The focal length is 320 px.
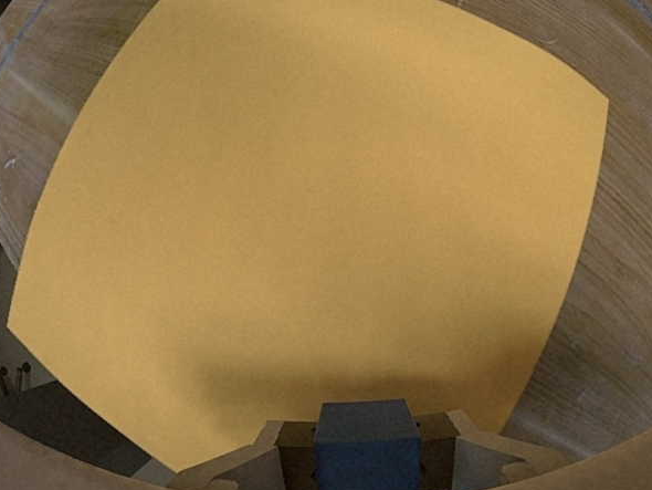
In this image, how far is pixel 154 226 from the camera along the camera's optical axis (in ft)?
0.472

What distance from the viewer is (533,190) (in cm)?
12.6

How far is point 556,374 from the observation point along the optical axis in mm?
117

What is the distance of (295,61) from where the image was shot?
0.144 m

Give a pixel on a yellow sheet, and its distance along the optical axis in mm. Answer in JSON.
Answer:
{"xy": [258, 231], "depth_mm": 137}

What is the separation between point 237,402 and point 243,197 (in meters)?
0.093

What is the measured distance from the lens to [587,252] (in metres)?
0.121

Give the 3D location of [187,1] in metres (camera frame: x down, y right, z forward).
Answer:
(-0.164, -0.097, 0.159)

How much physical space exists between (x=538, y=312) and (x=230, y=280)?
141mm

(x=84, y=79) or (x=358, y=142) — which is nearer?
(x=358, y=142)

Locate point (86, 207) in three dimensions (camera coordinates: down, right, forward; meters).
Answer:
(-0.024, -0.141, 0.151)

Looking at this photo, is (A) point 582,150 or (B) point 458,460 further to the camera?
(A) point 582,150

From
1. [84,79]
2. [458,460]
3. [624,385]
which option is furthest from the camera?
[84,79]

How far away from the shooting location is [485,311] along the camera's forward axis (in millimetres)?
124

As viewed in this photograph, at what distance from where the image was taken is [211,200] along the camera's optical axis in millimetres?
141

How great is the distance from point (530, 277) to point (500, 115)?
3.11 inches

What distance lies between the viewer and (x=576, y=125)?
12.6 cm

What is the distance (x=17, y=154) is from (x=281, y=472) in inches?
11.65
